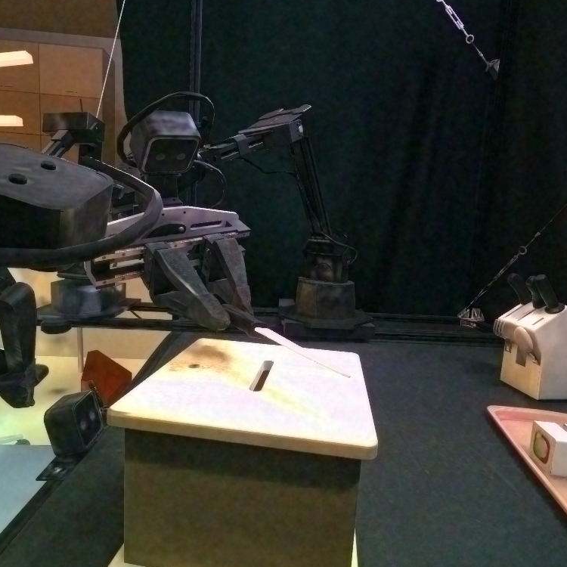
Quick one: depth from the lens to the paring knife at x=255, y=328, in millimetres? Approximately 263mm.
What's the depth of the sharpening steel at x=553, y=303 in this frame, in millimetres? Approximately 503mm.
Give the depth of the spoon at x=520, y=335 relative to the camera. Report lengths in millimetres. Approximately 509mm.
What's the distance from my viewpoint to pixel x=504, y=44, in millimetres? Approximately 873mm.
